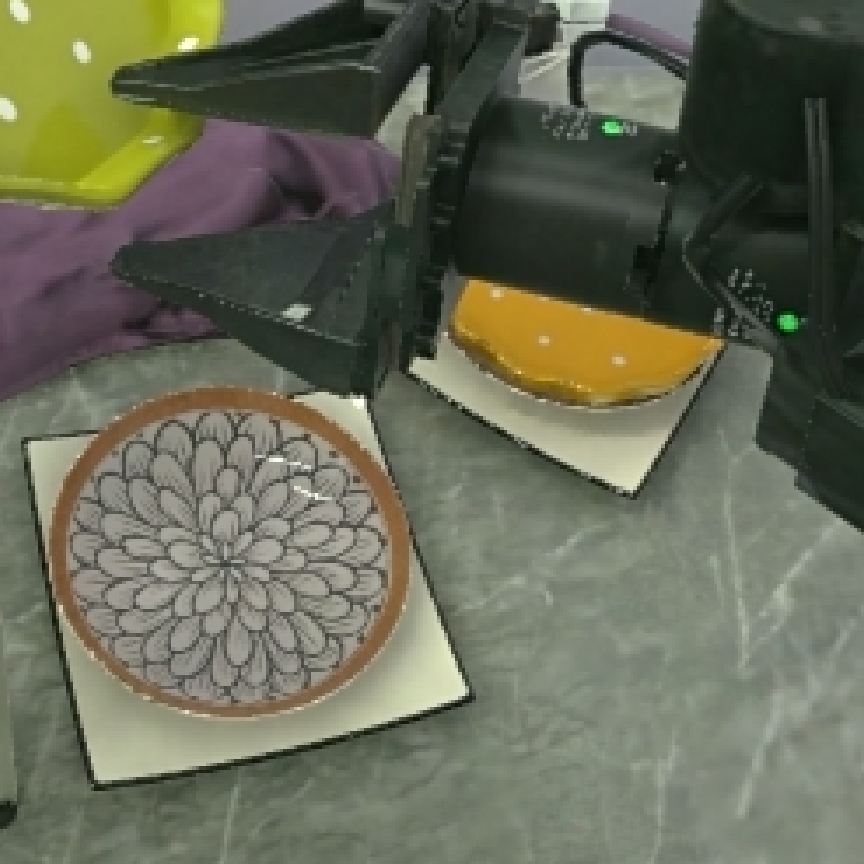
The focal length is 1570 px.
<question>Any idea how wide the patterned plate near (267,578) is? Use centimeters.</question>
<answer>20.5 cm</answer>
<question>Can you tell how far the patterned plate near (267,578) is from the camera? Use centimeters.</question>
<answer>90.4 cm</answer>
